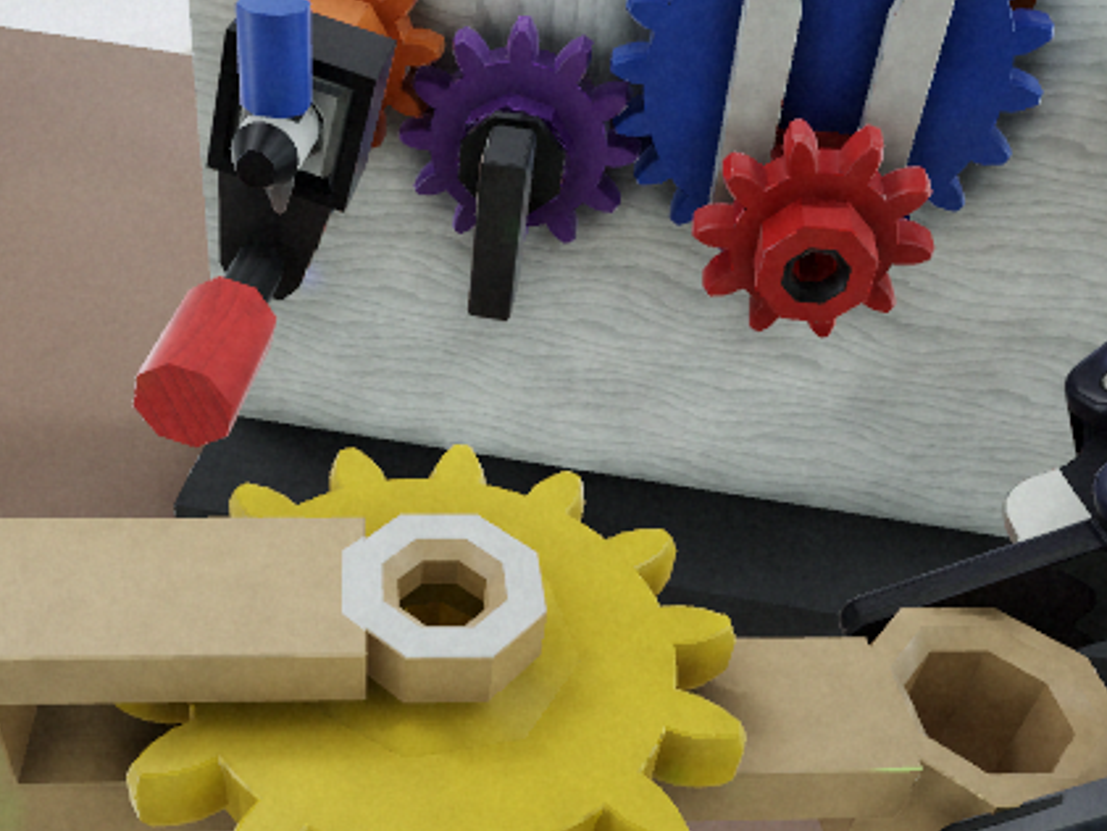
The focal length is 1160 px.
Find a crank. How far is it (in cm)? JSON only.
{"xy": [345, 56], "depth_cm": 27.0}
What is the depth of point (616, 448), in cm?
39.8
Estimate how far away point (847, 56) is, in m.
0.29
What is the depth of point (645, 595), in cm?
14.9
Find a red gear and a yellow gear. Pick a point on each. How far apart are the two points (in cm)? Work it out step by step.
Red gear: pixel (824, 222), depth ≈ 26.5 cm
Yellow gear: pixel (422, 782), depth ≈ 12.6 cm
Gap across the image ≈ 12.8 cm
Depth gap = 26.5 − 12.6 = 13.9 cm
Total distance = √(gap across the image² + depth gap²) = √(12.8² + 13.9²) = 18.9 cm
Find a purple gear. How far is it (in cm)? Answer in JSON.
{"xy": [545, 77], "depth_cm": 30.5}
